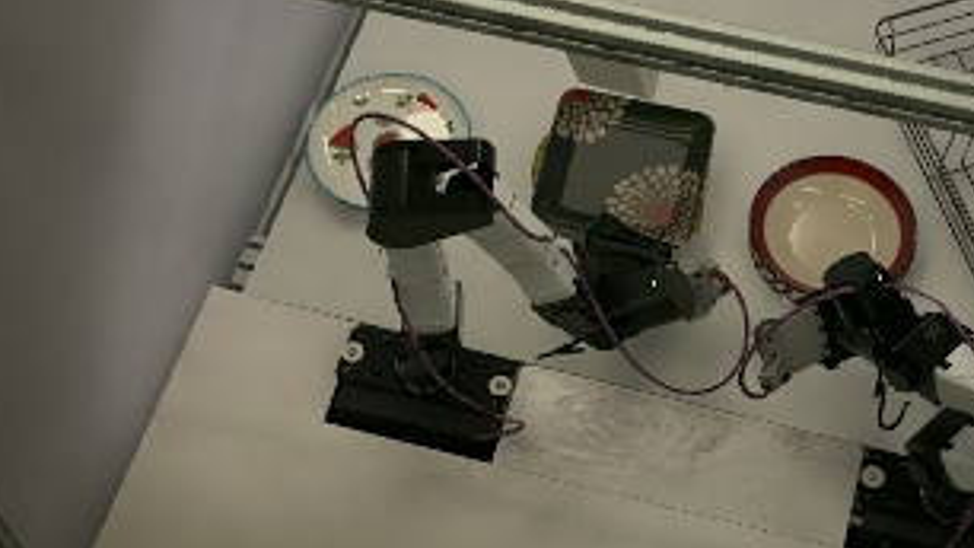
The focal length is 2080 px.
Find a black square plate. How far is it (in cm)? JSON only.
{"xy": [654, 148], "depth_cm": 251.0}
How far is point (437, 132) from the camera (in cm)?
256.1
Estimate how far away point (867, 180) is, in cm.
253.5
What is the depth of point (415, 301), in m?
2.21
